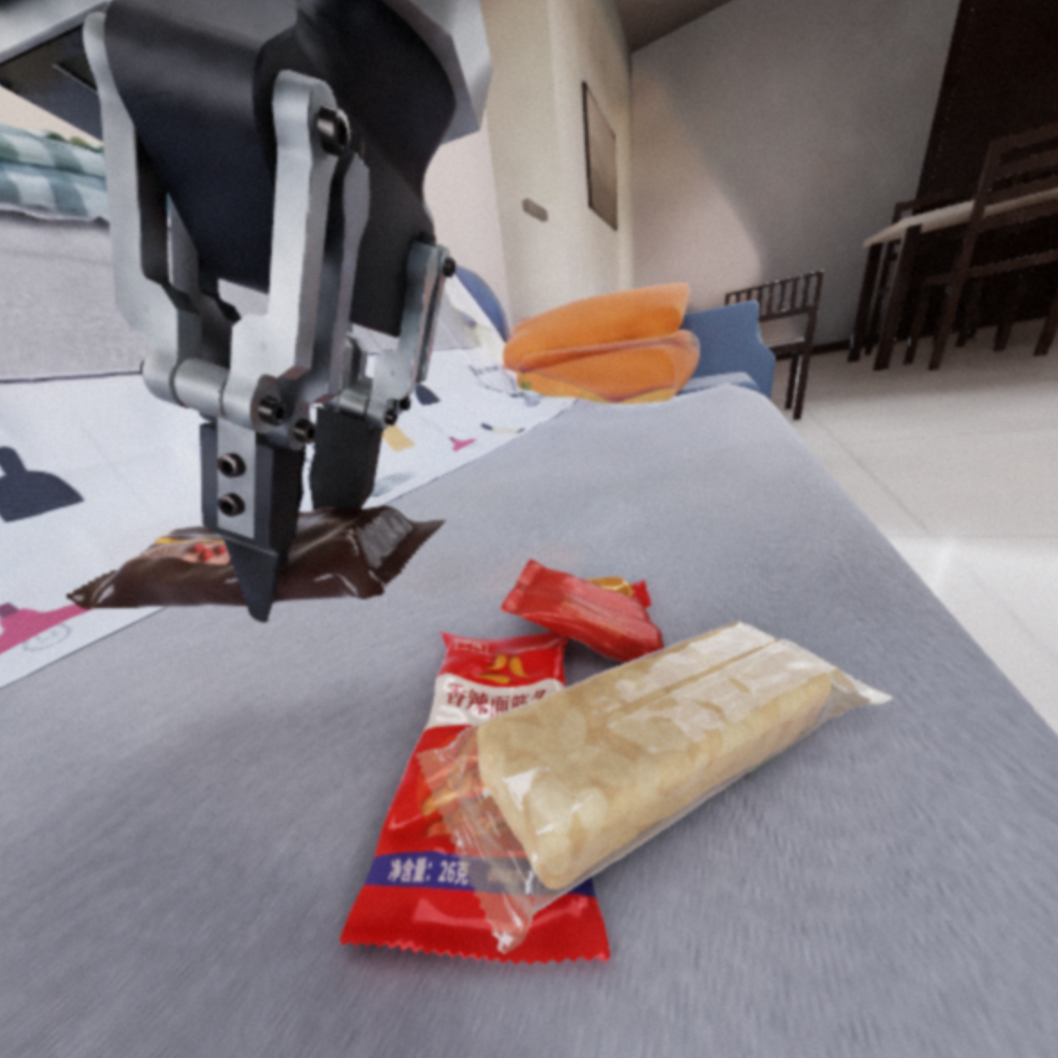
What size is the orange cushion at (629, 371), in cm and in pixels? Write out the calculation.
Physical span ≈ 43.5 cm
Edge pixels: (521, 389), (697, 361)
Apparent span = √((697 - 521)² + (389 - 361)²) = 178 px
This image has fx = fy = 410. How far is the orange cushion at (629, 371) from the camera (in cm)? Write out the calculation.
Distance from the camera = focal length · physical span / apparent span = 410 · 43.5 / 178 = 100.2 cm
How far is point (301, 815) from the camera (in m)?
0.136
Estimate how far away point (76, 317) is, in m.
0.435
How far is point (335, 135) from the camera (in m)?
0.063
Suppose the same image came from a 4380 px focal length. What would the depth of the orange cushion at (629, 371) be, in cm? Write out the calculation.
Distance from the camera = focal length · physical span / apparent span = 4380 · 43.5 / 178 = 1070.4 cm
